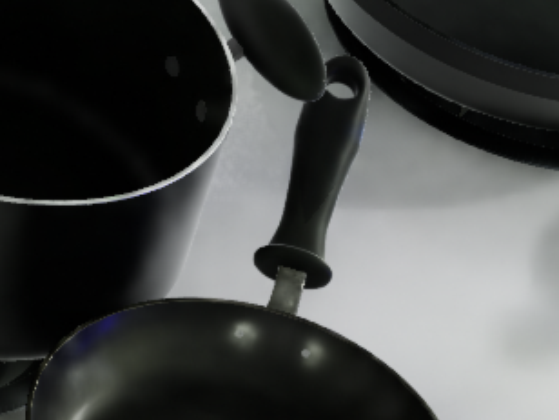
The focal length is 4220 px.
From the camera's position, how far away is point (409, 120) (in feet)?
7.246

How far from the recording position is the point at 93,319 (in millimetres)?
1954

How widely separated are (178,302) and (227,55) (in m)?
0.123

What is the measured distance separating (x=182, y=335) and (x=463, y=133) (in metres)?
0.282

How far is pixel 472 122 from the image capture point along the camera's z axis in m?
2.286

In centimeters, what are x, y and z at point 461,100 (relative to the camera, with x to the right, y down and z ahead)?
(9.5, -5.7, 219.5)

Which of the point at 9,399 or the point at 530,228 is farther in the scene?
the point at 530,228

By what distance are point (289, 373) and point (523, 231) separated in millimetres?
217

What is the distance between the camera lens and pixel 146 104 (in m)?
2.087

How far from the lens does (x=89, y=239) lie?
75.58 inches

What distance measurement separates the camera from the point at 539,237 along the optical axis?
7.090 ft

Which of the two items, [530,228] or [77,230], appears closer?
[77,230]

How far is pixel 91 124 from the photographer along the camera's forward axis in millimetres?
2110

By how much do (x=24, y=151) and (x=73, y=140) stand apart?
0.096 ft

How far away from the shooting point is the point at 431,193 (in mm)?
2167

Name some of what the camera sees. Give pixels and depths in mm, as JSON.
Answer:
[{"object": "black frying pan", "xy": [253, 408], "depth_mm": 1981}]

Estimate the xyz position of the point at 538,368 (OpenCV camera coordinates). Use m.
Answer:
(0.127, 0.078, 2.082)
